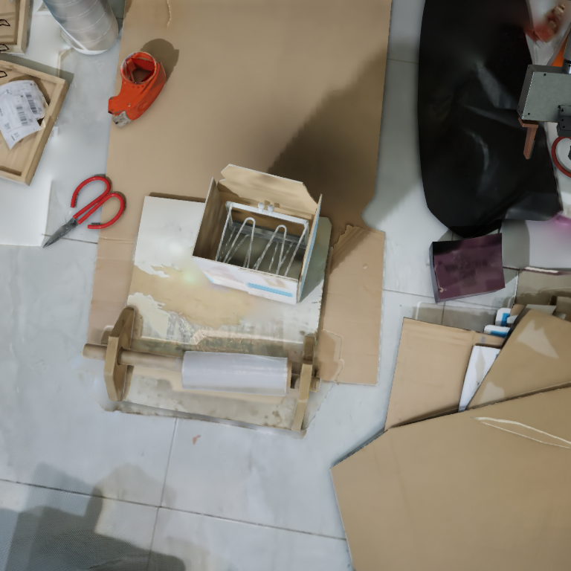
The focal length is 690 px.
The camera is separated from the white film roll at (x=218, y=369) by 1.3 metres.
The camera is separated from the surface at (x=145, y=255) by 1.5 metres.
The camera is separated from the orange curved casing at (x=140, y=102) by 1.5 metres.
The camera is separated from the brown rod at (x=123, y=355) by 1.4 metres.
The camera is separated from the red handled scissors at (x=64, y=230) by 1.5 metres.
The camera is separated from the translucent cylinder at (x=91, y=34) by 1.5 metres.
